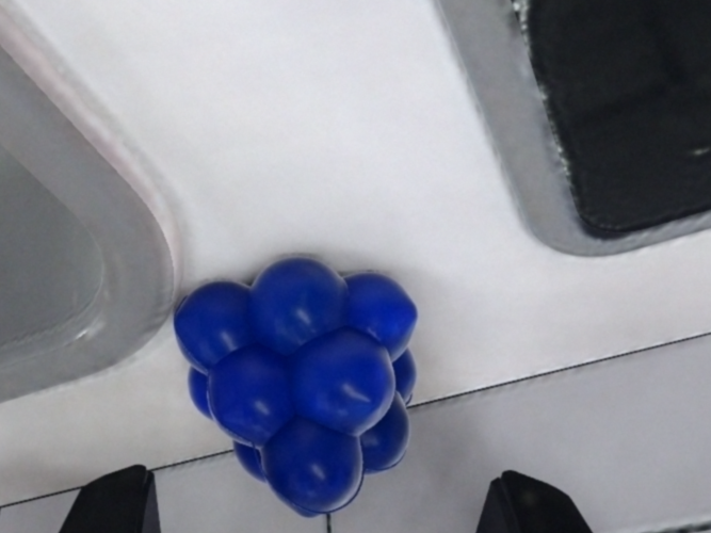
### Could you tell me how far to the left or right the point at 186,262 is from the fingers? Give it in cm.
2.2 cm left, approximately.

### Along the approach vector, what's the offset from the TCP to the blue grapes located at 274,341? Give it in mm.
18 mm forward.

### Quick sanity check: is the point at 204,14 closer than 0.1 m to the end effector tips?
yes

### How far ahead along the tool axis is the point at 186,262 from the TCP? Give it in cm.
Approximately 3.2 cm.

